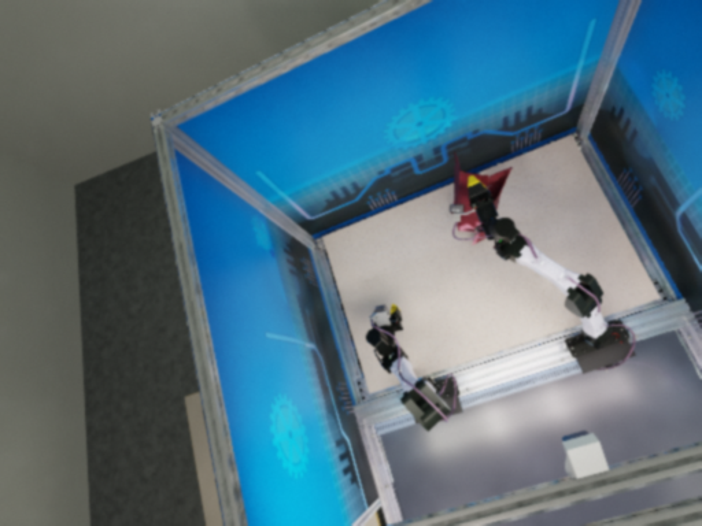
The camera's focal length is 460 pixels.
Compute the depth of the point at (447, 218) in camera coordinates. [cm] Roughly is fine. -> 189 centimetres
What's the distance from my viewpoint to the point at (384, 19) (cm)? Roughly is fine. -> 103 centimetres
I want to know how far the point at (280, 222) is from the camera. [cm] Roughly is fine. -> 176 centimetres
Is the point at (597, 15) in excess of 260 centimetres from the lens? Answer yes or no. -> no
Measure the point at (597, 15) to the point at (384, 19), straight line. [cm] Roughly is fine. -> 67 centimetres
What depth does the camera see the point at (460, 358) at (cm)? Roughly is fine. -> 174 centimetres
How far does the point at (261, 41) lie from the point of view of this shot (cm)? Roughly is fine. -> 276 centimetres
